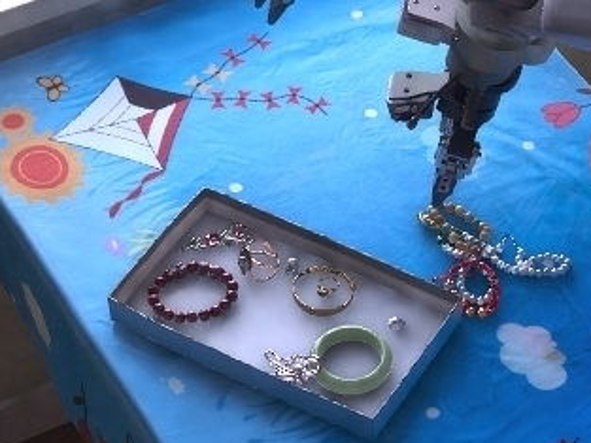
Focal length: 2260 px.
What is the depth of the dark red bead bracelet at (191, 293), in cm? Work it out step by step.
Physical span ≈ 8.8 cm
Edge pixels: (147, 293), (236, 293)
Span in the image = 236 - 147 = 89 px
Depth = focal length * physical span / span in the image = 2260 * 8.8 / 89 = 223.5 cm
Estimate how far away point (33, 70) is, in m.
2.434
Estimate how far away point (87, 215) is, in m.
2.310
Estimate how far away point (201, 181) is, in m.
2.346
